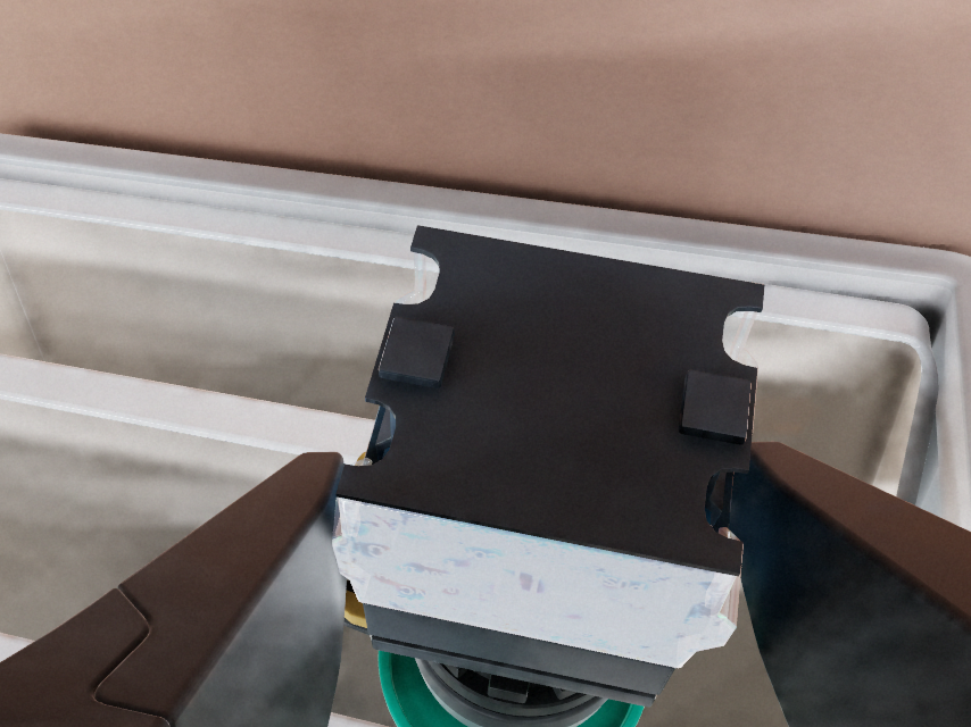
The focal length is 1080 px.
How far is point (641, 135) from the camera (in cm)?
25.8
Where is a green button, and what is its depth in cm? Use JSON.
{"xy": [525, 546], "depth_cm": 8.8}
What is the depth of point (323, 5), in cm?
26.1
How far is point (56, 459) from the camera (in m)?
0.262
